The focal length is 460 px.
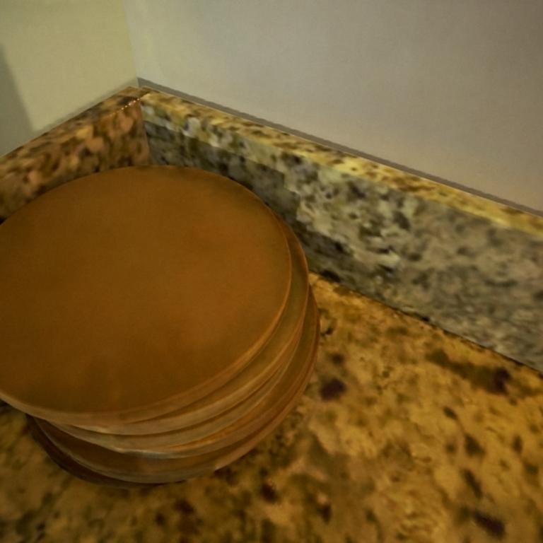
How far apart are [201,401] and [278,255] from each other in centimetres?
9.0

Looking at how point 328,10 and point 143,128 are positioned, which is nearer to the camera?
point 328,10

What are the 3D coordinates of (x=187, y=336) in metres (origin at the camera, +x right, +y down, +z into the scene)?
(-0.040, 0.030, 0.218)

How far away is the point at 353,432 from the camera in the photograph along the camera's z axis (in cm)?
27.2

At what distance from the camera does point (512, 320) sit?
28.8cm

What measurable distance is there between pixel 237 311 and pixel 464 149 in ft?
0.510

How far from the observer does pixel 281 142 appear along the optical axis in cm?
30.0

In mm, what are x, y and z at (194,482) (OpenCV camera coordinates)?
(-42, 114, 251)

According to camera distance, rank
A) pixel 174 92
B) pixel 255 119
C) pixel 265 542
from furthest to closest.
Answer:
pixel 174 92
pixel 255 119
pixel 265 542

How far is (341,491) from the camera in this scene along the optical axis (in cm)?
25.0

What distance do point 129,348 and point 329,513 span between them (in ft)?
0.443

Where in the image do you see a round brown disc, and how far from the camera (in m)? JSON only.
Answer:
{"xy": [131, 341], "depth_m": 0.215}

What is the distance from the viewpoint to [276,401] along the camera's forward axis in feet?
0.767

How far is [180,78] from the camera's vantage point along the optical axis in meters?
0.335

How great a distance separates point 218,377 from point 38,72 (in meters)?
0.222

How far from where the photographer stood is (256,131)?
12.11 inches

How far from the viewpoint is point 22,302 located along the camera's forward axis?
0.229 meters

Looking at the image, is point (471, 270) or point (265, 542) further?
point (471, 270)
